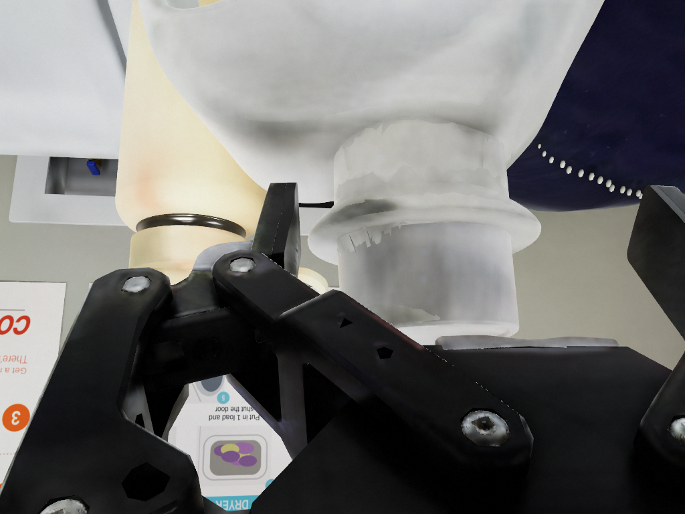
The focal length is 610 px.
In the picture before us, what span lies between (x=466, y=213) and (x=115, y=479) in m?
0.11

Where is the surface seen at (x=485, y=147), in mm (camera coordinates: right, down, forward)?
(41, -31, 175)

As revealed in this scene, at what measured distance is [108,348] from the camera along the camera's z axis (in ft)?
0.31

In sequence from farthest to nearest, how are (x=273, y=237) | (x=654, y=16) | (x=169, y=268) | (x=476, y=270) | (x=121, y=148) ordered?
(x=654, y=16) → (x=121, y=148) → (x=169, y=268) → (x=476, y=270) → (x=273, y=237)

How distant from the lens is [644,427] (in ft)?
0.25

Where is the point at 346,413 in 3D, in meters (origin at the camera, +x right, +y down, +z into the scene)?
(0.001, 0.022, 0.087)

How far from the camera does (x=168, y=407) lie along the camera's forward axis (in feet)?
0.38

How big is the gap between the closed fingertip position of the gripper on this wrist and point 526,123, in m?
0.04

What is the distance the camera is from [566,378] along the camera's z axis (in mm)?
92

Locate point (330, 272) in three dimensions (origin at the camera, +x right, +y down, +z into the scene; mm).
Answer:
(-18, 23, 898)

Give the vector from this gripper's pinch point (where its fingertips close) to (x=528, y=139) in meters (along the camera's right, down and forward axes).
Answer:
(0.031, -0.023, 0.040)

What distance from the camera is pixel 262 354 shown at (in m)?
0.12

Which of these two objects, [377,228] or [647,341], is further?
[647,341]

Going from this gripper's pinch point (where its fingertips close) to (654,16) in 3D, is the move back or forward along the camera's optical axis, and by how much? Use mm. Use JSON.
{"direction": "forward", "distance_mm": 238}

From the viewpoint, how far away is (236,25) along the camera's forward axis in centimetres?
18.1

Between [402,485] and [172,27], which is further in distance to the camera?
[172,27]

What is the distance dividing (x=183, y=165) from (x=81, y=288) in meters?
0.58

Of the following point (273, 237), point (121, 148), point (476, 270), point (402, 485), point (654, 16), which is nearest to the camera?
point (402, 485)

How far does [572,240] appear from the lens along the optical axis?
97.1 centimetres

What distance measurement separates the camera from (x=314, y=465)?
0.08 metres

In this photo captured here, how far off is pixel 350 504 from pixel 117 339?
0.149 feet

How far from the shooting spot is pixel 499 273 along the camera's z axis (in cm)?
16.5

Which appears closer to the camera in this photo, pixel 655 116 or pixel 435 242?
pixel 435 242

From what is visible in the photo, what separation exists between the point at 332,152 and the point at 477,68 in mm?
50

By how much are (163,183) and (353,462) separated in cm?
28.4

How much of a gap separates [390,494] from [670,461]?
0.108ft

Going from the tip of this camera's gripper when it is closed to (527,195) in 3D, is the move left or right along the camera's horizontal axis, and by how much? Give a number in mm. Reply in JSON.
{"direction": "right", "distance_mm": 115}
